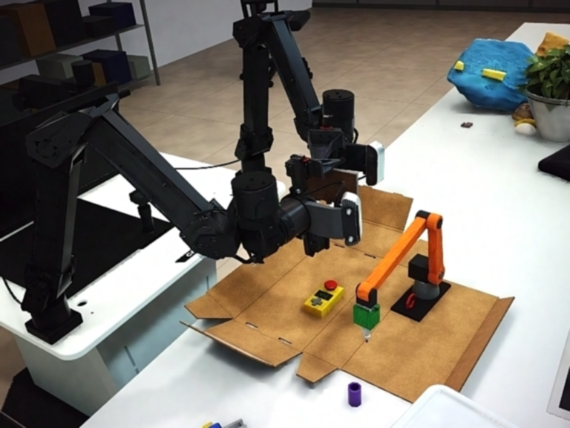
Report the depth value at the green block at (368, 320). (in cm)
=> It's roughly 78.1 cm from the lens.
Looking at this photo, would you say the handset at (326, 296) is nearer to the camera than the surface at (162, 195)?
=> no
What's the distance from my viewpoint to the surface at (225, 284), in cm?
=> Somewhere near 97.8 cm.
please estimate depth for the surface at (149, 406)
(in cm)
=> 79.5 cm, roughly.
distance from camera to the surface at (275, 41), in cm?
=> I'd say 109.4 cm.
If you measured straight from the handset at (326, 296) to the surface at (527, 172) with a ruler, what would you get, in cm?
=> Roughly 67.5 cm in a straight line.
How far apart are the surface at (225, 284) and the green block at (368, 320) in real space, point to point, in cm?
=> ~29.9 cm
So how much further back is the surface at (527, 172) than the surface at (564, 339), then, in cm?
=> Something like 47.8 cm.
